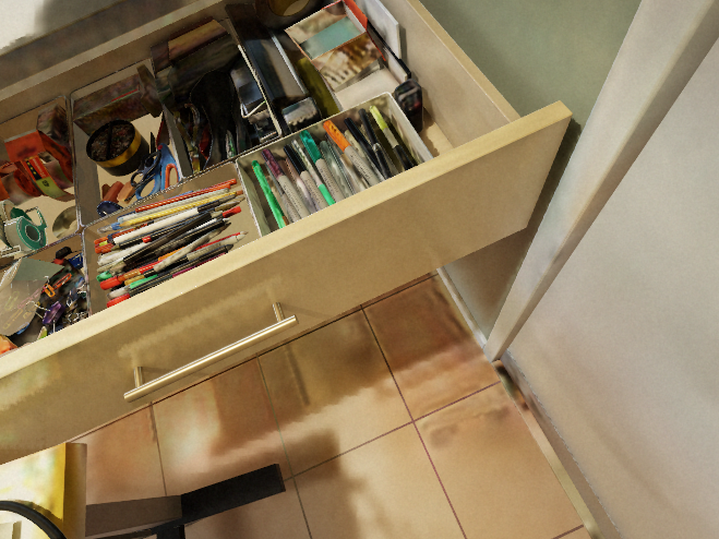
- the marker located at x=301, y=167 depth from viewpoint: 529 mm
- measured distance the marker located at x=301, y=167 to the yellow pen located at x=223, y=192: 114 mm
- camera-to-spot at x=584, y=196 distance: 408 mm
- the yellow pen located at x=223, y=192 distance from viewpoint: 546 mm
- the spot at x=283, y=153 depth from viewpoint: 566 mm
